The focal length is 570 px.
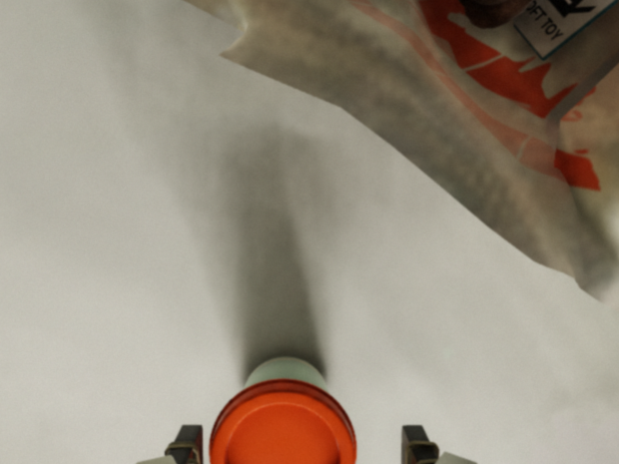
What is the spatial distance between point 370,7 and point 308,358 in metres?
0.14

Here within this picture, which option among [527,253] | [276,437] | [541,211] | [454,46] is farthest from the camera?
[454,46]

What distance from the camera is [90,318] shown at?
0.797 feet

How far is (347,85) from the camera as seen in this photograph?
14.0cm

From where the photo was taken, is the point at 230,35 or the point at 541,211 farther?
the point at 230,35

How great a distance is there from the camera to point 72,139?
23.6 centimetres

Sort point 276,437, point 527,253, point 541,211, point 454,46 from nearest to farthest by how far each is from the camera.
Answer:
point 527,253
point 541,211
point 276,437
point 454,46

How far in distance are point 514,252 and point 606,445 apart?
0.10 meters

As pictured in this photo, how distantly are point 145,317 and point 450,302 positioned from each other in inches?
5.18

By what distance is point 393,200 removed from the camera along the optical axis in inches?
9.49

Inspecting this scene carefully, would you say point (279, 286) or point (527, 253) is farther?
point (279, 286)

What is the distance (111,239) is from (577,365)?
20.9 cm

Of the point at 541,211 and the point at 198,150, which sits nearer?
the point at 541,211

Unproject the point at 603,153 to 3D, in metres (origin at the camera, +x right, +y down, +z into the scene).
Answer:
(0.096, -0.026, 0.186)

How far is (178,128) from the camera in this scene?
0.775 feet

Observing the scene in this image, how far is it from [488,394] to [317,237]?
102 mm

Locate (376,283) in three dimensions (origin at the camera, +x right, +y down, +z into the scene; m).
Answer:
(0.029, 0.022, 0.244)

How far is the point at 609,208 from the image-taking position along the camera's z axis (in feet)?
0.59

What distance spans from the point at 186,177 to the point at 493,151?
0.421ft

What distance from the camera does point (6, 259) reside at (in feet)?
0.79

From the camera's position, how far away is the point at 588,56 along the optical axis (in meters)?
0.23

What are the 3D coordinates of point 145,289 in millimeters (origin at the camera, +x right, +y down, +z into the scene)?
(-70, 25, 242)

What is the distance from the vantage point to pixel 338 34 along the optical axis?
15.7 cm
